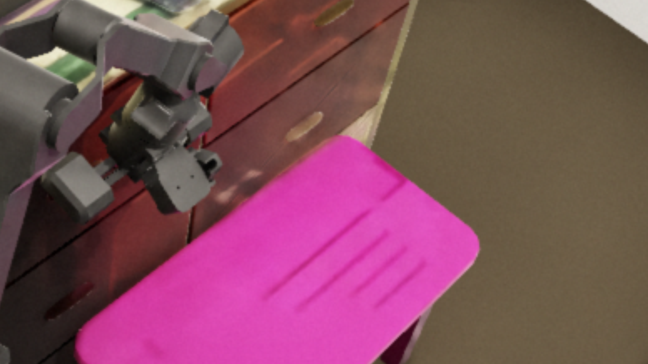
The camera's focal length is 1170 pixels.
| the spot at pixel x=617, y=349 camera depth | 2.12 m. |
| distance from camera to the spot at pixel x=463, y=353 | 2.05 m. |
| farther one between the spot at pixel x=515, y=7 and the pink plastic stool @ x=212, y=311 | The spot at pixel x=515, y=7. |
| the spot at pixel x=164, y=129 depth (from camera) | 1.05 m. |
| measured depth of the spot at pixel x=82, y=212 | 1.11 m. |
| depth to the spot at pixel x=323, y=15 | 1.58 m. |
